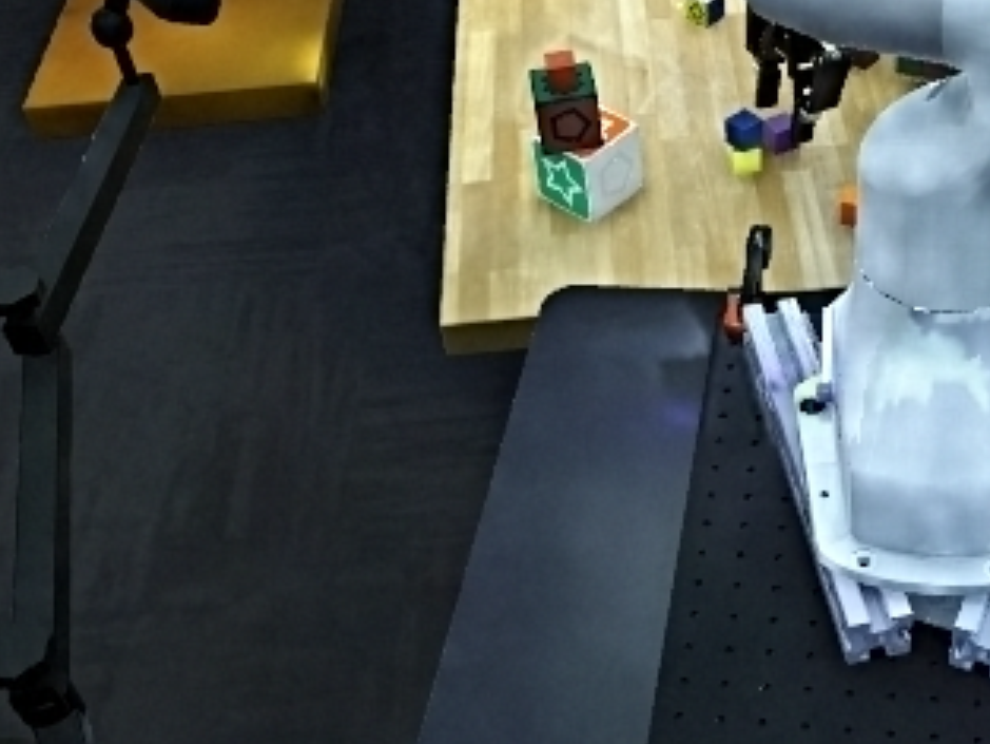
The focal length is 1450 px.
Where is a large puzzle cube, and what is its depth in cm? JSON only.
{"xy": [602, 182], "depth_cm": 128.0}
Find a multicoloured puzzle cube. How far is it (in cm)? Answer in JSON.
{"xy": [567, 131], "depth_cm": 124.3}
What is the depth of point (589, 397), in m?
1.090
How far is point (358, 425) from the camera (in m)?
2.184
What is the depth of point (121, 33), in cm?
88.3
